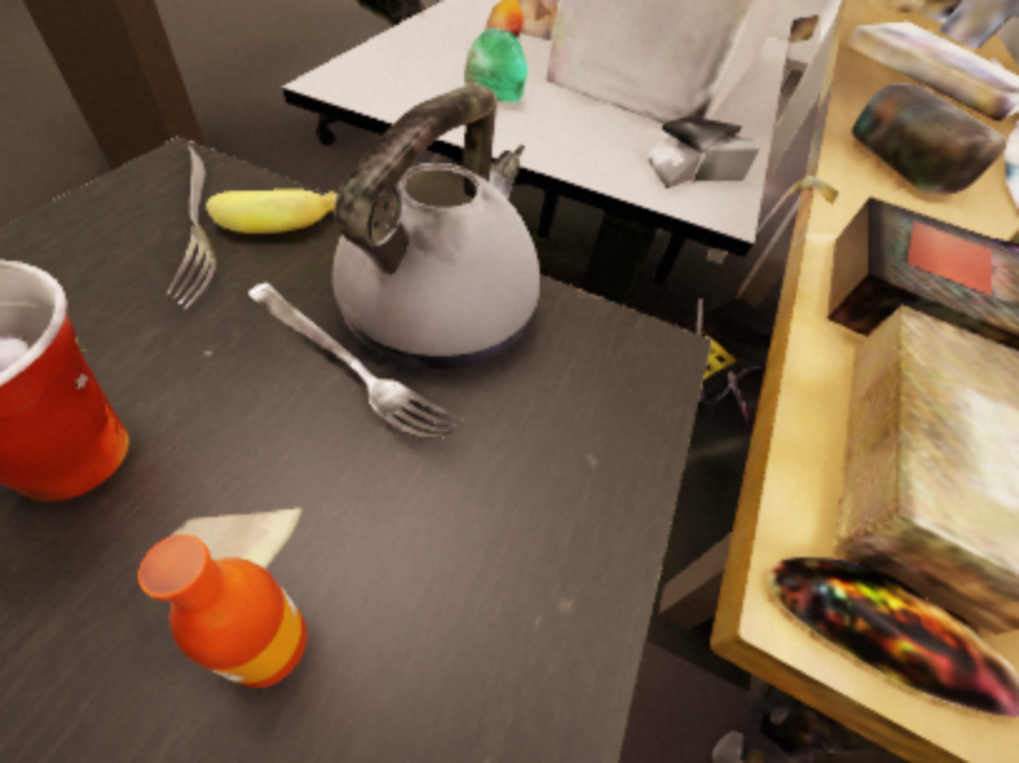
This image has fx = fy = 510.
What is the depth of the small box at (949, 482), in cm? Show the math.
Real size ~ 16.7 cm
Endpoints: (924, 313), (970, 622)
Apparent size = sqrt((970 - 924)**2 + (622 - 313)**2) = 312 px
Depth = focal length * real size / apparent size = 510 * 16.7 / 312 = 27.3 cm
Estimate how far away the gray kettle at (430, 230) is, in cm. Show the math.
Real size ~ 14.7 cm
Endpoints: (414, 105), (448, 368)
Apparent size = sqrt((448 - 414)**2 + (368 - 105)**2) = 265 px
Depth = focal length * real size / apparent size = 510 * 14.7 / 265 = 28.3 cm
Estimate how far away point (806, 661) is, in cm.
21.7
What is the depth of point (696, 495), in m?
1.120
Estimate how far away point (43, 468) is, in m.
0.223
